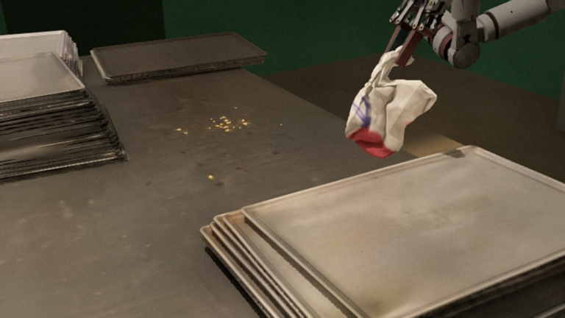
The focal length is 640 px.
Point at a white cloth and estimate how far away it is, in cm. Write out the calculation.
Location: (382, 115)
Opposite edges: (364, 85), (413, 120)
Apparent size = sqrt((413 - 364)^2 + (120 - 85)^2) = 60 px
True size: about 10.2 cm
Distance = focal length * true size / apparent size = 640 * 10.2 / 60 = 108.8 cm
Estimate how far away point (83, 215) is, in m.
1.086
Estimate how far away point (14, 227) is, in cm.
105.4
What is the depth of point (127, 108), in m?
1.579
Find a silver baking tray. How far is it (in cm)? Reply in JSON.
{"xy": [425, 224], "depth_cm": 90.3}
